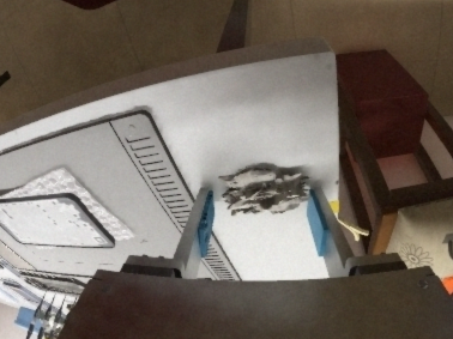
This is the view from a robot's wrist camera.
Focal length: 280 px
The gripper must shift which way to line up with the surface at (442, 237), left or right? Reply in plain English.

Relative to the end effector, the surface at (442, 237) falls on the right.

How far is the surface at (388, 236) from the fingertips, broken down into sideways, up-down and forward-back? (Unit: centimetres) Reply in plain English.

The hand-frame displacement from the fingertips to the surface at (388, 236) is 21.9 cm to the right, 17.7 cm down and 17.0 cm forward.

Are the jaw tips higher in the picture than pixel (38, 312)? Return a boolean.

True.

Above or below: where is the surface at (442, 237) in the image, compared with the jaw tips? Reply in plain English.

In the image, the surface at (442, 237) is below the jaw tips.

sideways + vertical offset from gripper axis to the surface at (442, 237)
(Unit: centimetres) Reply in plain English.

The sideways and vertical offset from the gripper's axis to the surface at (442, 237) is 26.6 cm to the right and 12.9 cm down.

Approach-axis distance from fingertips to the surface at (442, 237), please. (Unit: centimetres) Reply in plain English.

Depth-wise, along the approach, the surface at (442, 237) lies in front of the fingers by 9.5 cm.

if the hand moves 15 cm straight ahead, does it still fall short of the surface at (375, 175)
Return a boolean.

True

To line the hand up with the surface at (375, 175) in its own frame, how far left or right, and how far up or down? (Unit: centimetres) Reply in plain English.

To center the surface at (375, 175) on the tool axis, the gripper moves 24.0 cm to the right and 13.1 cm down.

